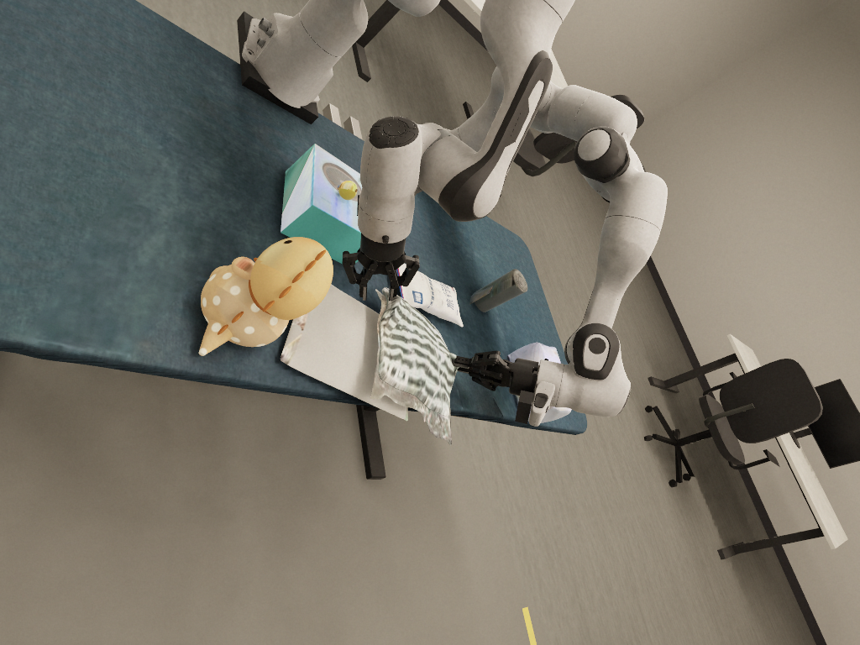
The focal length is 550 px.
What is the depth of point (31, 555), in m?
1.138
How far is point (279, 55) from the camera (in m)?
1.102
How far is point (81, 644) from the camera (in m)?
1.134
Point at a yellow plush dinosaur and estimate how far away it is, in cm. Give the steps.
Pixel: (300, 275)
Edges: (205, 319), (333, 268)
Apparent size = sqrt((333 - 205)^2 + (319 - 268)^2) = 138 px
Actual size ≈ 19.4 cm
Distance = focal length * actual size / apparent size = 550 * 19.4 / 138 = 77.3 cm
